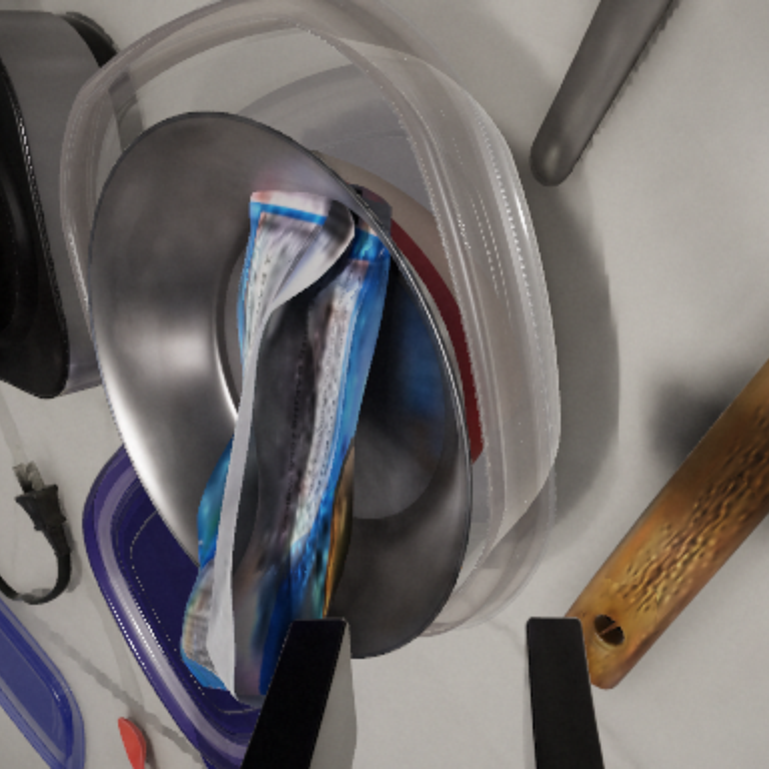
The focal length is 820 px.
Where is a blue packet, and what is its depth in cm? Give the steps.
Position in the image: (319, 291)
Opposite edges: (228, 441), (354, 462)
Span in pixels = sqrt((354 - 228)^2 + (462 - 441)^2) = 128 px
Actual span ≈ 3.0 cm
Distance from the camera = focal length * actual span / span in pixels = 820 * 3.0 / 128 = 19.2 cm
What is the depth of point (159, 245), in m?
0.216
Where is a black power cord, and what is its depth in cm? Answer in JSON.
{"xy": [41, 495], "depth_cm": 44.3}
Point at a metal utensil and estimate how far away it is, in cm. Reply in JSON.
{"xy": [627, 19], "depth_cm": 17.7}
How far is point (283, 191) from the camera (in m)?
0.196
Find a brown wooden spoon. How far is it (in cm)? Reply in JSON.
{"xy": [693, 513], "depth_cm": 19.6}
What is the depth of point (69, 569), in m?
0.461
